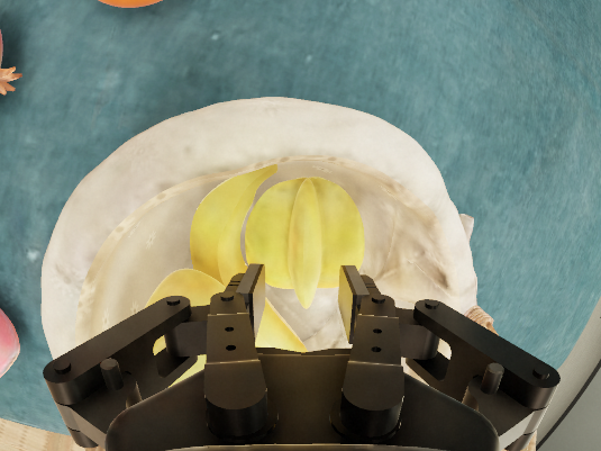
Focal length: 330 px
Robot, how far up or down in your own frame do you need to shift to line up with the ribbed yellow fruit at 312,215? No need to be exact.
up 3 cm

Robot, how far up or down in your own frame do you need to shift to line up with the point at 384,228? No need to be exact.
up 2 cm

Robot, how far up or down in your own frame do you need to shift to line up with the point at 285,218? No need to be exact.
up 3 cm

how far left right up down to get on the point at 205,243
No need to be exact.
left 5 cm, up 1 cm

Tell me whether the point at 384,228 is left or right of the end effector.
right

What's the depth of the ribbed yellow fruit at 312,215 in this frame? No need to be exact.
16 cm

